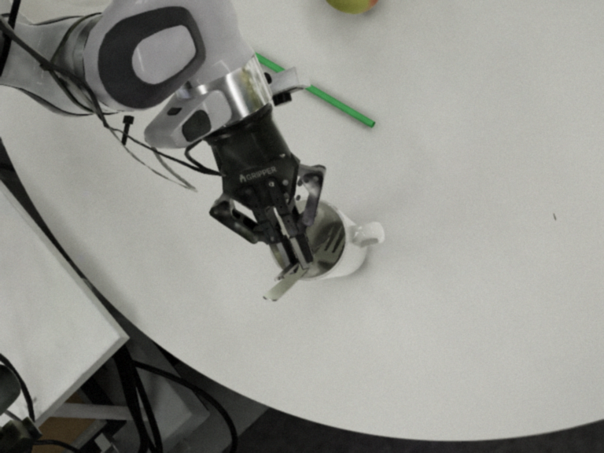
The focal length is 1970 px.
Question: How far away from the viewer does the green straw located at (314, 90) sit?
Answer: The depth is 2.18 m.

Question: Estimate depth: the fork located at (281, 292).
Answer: 2.02 m.

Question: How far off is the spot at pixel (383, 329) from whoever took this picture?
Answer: Its depth is about 2.14 m.

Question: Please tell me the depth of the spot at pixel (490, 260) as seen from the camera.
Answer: Roughly 2.11 m from the viewpoint.

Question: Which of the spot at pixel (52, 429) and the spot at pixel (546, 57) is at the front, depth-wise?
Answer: That would be the spot at pixel (546, 57).

